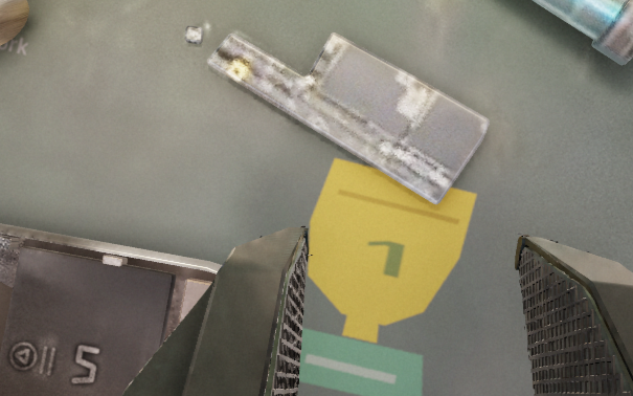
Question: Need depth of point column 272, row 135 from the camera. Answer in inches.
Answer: approx. 6.9in

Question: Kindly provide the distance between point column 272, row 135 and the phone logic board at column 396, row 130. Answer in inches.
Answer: approx. 1.2in

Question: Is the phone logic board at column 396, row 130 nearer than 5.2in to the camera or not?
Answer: nope

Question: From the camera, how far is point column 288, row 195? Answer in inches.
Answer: approx. 6.9in

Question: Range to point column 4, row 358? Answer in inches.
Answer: approx. 6.7in

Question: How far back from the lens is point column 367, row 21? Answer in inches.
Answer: approx. 7.0in

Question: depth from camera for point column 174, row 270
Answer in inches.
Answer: approx. 6.8in

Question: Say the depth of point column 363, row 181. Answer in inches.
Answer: approx. 6.9in

